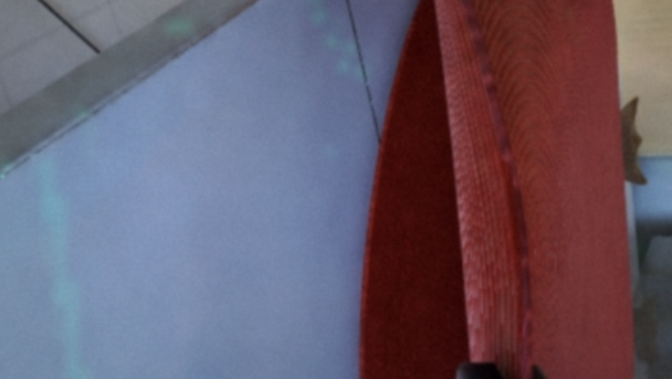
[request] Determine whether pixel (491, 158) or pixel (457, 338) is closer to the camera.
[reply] pixel (491, 158)
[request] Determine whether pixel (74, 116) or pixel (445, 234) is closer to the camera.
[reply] pixel (74, 116)
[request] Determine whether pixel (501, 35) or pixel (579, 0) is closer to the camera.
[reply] pixel (501, 35)
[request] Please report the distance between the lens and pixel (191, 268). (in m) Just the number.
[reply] 0.243
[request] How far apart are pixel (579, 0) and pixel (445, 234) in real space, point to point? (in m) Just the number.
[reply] 0.120
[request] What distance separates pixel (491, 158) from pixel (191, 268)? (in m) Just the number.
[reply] 0.113
